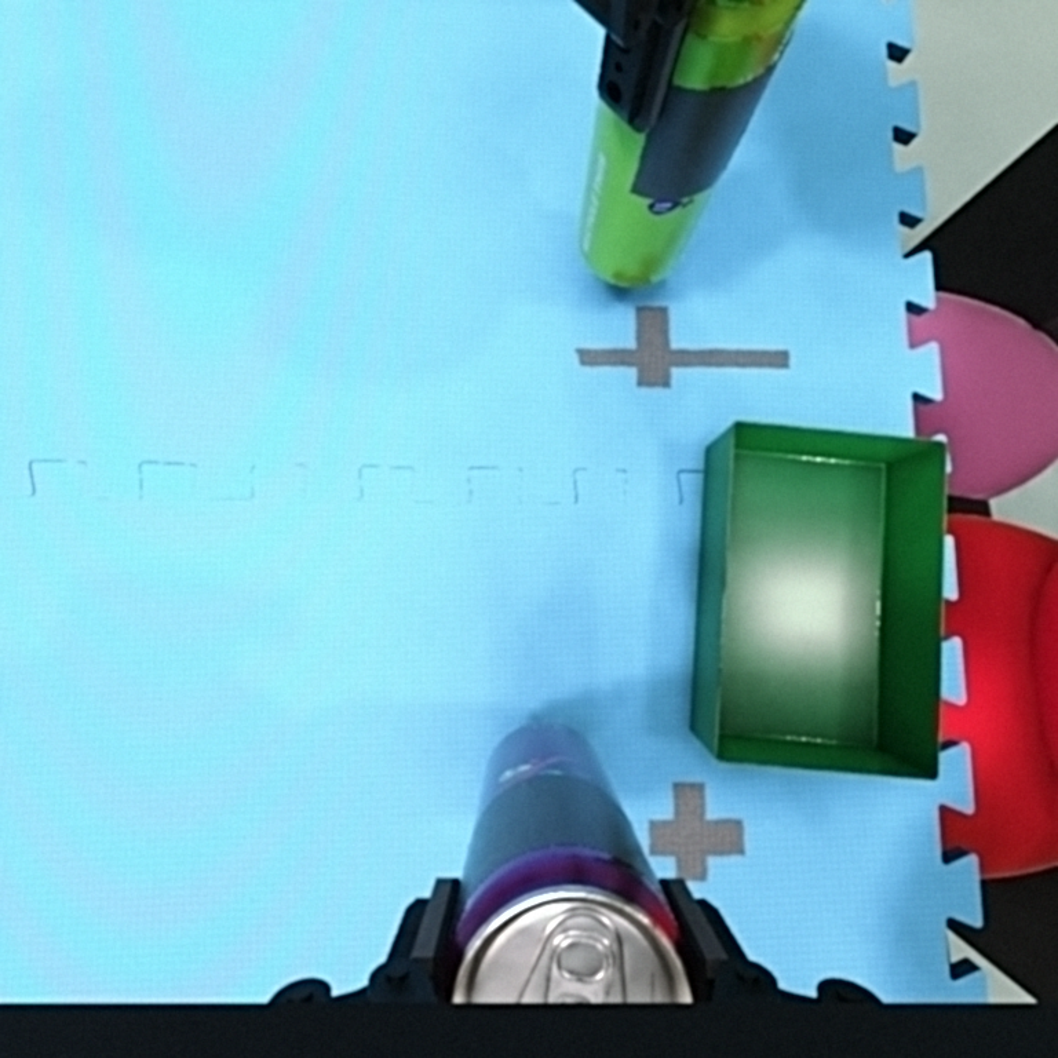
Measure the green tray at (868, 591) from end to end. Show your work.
Physical size ≈ 16.8 cm
Opposite edges: (812, 771), (831, 430)
Size in pixels = √((831 − 812)² + (771 − 430)²) = 342 px
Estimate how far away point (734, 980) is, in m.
0.113
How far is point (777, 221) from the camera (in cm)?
32.4
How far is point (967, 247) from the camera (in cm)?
46.9
